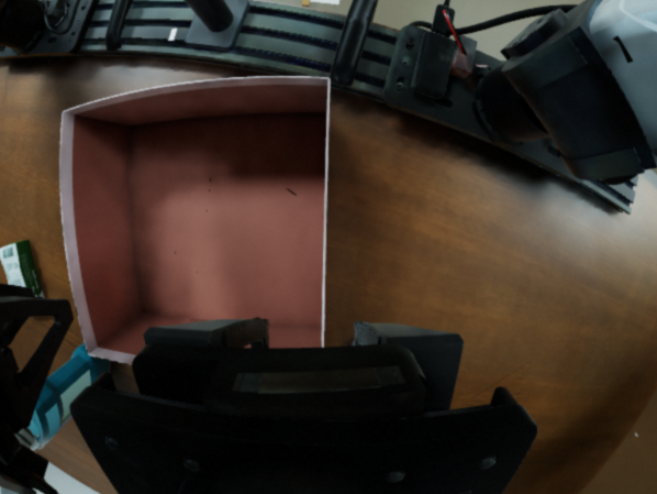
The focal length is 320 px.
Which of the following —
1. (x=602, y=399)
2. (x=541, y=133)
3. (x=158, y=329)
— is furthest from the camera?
(x=602, y=399)

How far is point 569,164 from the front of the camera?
0.420 ft

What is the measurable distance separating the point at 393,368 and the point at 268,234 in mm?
215

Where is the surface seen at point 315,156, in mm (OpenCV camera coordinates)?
(-10, -73, 252)

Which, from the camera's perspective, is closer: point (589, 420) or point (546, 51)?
point (546, 51)

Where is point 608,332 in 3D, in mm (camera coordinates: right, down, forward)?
(362, 112, 291)

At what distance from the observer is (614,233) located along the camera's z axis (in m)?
0.26

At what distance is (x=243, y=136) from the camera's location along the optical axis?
0.816ft

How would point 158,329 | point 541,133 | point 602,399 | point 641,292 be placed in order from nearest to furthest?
point 158,329
point 541,133
point 641,292
point 602,399

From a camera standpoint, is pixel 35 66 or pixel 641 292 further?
pixel 641 292

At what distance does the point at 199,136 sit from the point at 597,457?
2.593ft

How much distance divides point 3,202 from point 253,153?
367 mm

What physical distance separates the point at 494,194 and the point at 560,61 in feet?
0.60

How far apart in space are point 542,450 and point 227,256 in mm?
507

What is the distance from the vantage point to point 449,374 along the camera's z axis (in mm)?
76

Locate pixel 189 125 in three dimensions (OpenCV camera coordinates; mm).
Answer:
(-121, -105, 246)

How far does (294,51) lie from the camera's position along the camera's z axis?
8.55 inches

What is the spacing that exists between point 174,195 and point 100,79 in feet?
0.52

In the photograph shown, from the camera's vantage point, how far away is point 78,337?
298 mm

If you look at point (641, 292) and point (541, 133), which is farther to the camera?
point (641, 292)

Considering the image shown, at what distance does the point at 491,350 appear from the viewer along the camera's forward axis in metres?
0.29

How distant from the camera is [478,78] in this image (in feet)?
0.68

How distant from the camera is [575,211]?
260 millimetres
